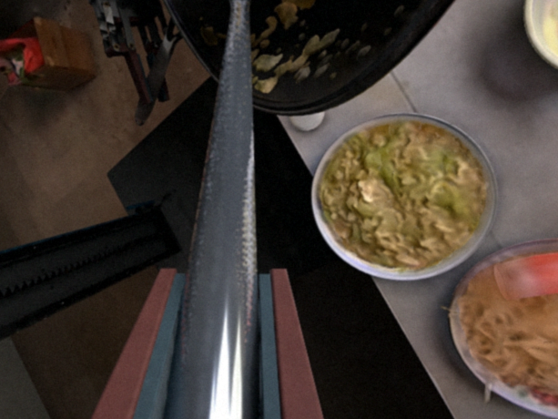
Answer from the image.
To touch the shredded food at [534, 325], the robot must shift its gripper 279mm right, 189mm down and 153mm forward.
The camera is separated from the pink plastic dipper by 252mm.
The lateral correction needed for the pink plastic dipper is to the right.
